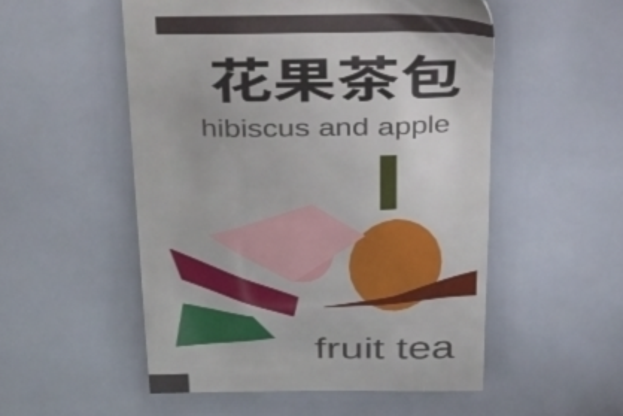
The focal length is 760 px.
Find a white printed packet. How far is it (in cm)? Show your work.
Position in the image: (295, 123)
Endpoints: (134, 178), (490, 176)
Span in the image = √((490 − 134)² + (178 − 176)²) = 356 px
True span ≈ 6.9 cm
Distance from the camera = focal length × true span / span in the image = 760 × 6.9 / 356 = 14.7 cm
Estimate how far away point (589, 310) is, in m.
0.159
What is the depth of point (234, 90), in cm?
14.3
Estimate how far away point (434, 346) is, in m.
0.157
